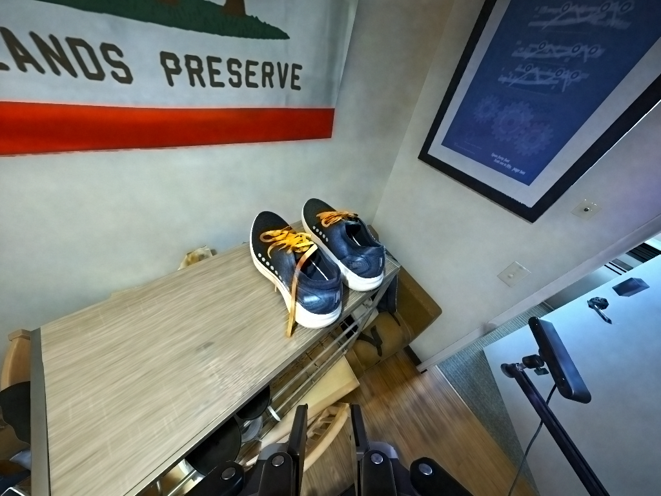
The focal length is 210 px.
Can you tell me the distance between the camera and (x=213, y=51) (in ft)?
2.056

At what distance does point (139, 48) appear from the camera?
55.6cm

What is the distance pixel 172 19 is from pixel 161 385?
86.9cm

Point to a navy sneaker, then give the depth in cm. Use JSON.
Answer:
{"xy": [314, 302], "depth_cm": 33.3}

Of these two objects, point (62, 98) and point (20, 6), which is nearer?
point (20, 6)

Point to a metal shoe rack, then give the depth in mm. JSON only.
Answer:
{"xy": [100, 404], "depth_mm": 274}

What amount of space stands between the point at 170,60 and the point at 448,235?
53.06 inches

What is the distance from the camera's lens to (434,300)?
1.359 meters

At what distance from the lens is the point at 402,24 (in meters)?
0.836

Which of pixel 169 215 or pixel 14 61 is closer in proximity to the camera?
pixel 14 61

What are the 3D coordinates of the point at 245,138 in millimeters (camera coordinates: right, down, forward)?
(-341, -440, 827)

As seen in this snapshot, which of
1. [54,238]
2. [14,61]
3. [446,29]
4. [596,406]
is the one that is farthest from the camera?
[596,406]

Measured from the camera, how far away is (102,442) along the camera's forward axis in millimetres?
251

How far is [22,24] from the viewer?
460 millimetres

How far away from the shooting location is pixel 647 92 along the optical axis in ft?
1.807

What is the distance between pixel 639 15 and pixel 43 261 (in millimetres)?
2026

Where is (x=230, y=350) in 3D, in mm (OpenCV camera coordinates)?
(-166, 169, 340)

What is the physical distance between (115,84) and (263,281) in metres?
0.713

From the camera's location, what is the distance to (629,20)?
1.809ft
